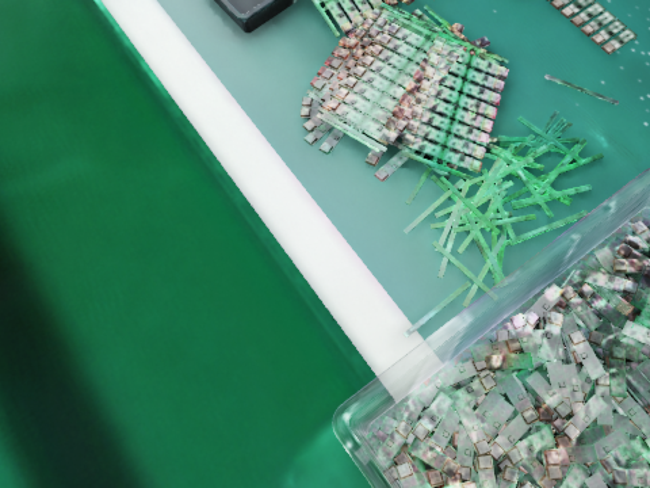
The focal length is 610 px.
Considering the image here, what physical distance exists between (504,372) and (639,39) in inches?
12.30

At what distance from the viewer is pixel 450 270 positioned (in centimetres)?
44.3

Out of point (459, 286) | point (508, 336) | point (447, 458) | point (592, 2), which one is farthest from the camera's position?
point (592, 2)

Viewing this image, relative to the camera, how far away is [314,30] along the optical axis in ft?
1.765

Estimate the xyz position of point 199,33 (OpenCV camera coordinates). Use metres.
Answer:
(-0.112, -0.189, 0.549)

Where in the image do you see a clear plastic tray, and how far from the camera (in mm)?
(438, 349), 393 mm

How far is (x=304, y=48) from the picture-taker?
0.532m

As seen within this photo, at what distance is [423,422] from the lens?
0.384 meters

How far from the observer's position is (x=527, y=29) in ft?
1.696

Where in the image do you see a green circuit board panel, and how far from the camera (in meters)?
(419,128), 0.466 meters

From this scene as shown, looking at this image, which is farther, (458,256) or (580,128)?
(580,128)

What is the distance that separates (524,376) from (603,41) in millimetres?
297

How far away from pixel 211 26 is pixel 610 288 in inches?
15.69

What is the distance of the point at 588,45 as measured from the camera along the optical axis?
50.5 cm

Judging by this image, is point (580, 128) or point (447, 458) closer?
point (447, 458)

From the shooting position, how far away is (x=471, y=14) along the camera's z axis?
1.734ft

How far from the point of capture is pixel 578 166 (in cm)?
45.8

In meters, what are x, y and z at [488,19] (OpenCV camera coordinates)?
(0.142, -0.195, 0.525)

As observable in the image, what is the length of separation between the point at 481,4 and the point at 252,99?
219 millimetres
